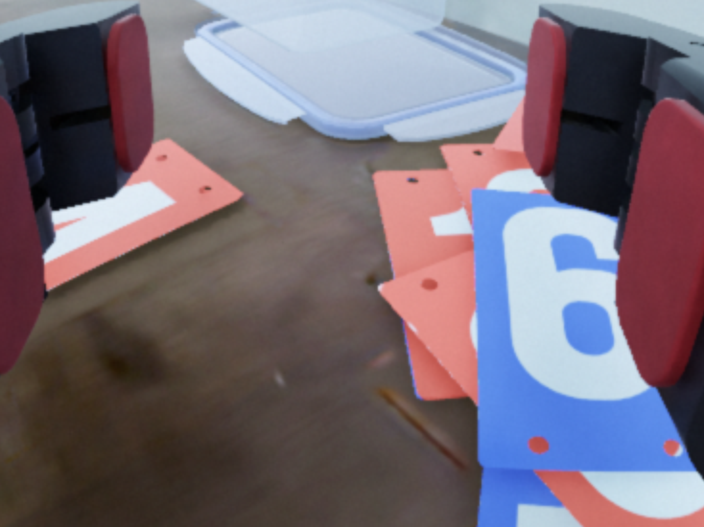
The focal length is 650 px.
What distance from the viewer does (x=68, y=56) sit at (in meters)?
0.12

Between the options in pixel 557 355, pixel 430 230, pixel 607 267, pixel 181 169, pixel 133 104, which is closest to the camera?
pixel 133 104

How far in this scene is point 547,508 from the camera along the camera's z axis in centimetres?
16.5

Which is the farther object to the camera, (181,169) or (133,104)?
(181,169)

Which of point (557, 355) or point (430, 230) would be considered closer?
point (557, 355)

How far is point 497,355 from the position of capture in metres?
0.20

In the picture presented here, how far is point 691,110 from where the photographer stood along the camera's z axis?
0.07 metres

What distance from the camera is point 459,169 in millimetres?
309

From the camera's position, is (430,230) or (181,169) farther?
(181,169)

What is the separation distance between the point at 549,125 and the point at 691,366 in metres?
0.07

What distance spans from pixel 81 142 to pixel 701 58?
11.5cm

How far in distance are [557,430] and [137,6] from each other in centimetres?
16.4

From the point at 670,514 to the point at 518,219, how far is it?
5.43 inches

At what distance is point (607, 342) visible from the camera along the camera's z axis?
20.9 centimetres

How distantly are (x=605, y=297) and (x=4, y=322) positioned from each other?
203 mm

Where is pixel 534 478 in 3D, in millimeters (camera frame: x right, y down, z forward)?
(52, 61, 173)

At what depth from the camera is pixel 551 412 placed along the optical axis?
0.613 feet

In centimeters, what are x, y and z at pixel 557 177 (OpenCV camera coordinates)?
(4.3, -1.8, 13.1)

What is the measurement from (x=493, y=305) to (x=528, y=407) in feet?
0.15

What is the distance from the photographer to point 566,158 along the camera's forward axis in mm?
128

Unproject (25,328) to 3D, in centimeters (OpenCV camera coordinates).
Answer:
(-4.6, 0.9, 8.3)

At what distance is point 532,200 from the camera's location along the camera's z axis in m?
0.27

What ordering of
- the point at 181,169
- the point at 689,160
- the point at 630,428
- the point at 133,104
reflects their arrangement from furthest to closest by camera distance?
1. the point at 181,169
2. the point at 630,428
3. the point at 133,104
4. the point at 689,160
